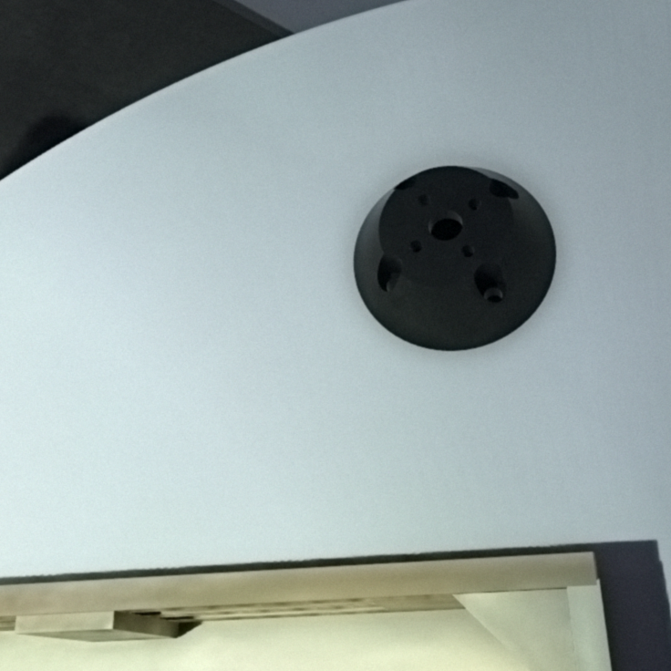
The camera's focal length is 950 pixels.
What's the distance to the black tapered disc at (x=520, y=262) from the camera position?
32.1 centimetres.
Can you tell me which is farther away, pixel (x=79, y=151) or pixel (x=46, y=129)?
Pixel (x=46, y=129).
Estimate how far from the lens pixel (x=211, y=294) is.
36.2 centimetres.
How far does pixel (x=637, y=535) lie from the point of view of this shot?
30.1 centimetres.
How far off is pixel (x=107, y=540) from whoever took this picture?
33.8 centimetres.
